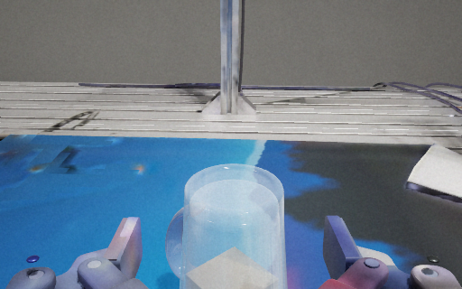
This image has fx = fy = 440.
How far does the spot at 411,209 sit to either side of the jaws? Answer in inches. Round it. Return JSON. Positive means right. Answer: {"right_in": 8}
How far does the spot at 361,244 sit to either side of the jaws? Answer in inches. Round it. Return JSON. Positive means right. Answer: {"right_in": 5}
How far does the spot at 345,213 sit to either side of the jaws? Answer in inches. Round it. Return JSON. Positive means right. Answer: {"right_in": 5}
Left or right: where is the clear cup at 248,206 relative to the jaws? Return JSON. Answer: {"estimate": "right"}
1 inch forward along the gripper axis — would that still leave it short of the clear cup? Return JSON. Answer: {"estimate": true}
How far does the hand need to go straight ahead to be even with the spot at 361,244? Answer in inches. Round it. Return JSON. Answer: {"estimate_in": 8}
